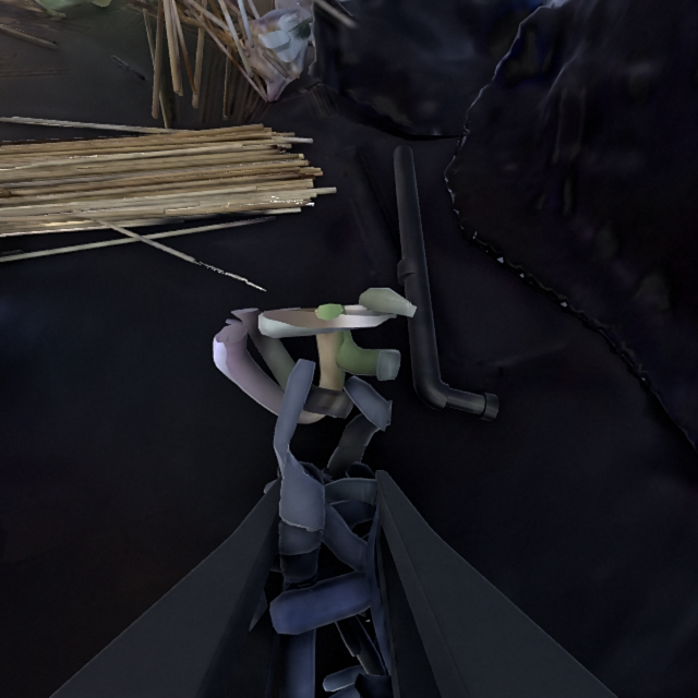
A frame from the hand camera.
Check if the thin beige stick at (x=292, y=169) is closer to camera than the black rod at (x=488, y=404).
No

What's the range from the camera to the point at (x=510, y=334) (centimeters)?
16.7 cm

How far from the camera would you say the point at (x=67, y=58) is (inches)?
9.7 in

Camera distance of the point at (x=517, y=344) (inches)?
6.5 in

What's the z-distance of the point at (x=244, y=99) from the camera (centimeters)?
23.6 cm

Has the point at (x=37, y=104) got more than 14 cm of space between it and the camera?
Yes

